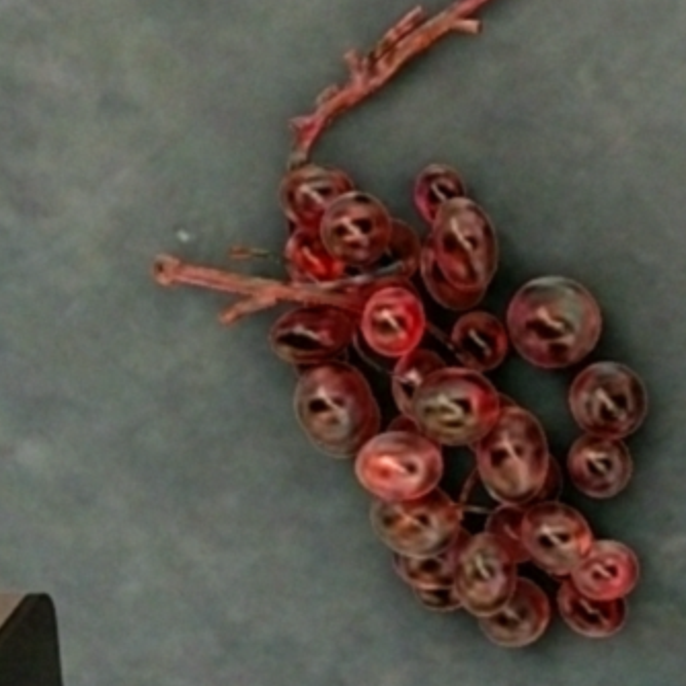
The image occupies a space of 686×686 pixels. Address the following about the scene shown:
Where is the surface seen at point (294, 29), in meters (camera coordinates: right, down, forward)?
(-0.011, -0.074, 0.322)

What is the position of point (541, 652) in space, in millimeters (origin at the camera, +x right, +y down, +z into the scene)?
(52, 81, 347)

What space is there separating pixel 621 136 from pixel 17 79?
145 millimetres

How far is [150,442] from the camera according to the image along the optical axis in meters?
0.344

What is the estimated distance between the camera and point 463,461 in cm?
33.9

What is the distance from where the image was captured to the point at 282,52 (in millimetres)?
323

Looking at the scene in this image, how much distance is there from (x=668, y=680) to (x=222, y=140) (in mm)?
180

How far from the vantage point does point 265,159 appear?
32.8cm

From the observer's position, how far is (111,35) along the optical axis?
32.6 cm

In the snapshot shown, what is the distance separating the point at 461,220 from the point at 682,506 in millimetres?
98

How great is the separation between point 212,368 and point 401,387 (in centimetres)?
5.1

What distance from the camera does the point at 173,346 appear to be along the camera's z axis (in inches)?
13.35

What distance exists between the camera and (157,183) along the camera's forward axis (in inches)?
13.06

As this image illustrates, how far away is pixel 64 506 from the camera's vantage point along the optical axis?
34.9 centimetres

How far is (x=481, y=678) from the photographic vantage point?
1.147ft

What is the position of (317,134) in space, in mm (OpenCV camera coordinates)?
(-6, -50, 326)

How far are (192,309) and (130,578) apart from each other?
2.89 inches
